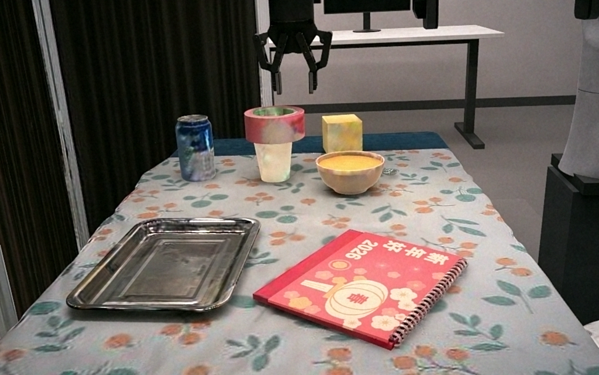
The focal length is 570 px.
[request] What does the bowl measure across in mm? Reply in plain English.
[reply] Close to 105 mm.
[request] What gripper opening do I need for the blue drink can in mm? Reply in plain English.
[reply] Somewhere near 65 mm.
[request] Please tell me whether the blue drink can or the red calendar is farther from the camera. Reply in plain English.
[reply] The blue drink can, I'd say.
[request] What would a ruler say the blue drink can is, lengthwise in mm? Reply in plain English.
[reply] Best guess, 127 mm.
